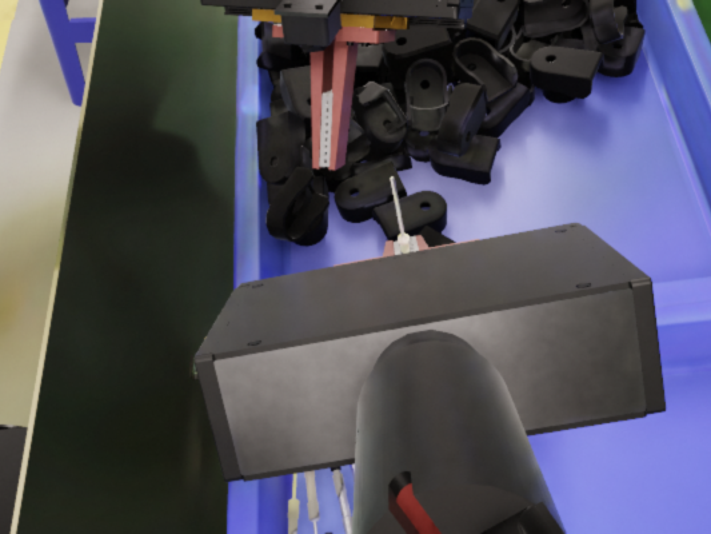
Q1. Camera distance of the spot at x=16, y=515?
A1. 47.5 cm

Q2. Need the closer of the spot at x=270, y=262 and the spot at x=586, y=239 to the camera.
A2. The spot at x=586, y=239

Q3. Tell me how far it is between the spot at x=586, y=239 and the spot at x=391, y=439.
A3. 15.0 cm

Q4. Camera-wise, the spot at x=394, y=366 or the spot at x=424, y=453, which is closer?
A4. The spot at x=424, y=453

Q5. The spot at x=391, y=439 vs the spot at x=472, y=497: is the first one nearer the camera? Answer yes or no.
A5. No

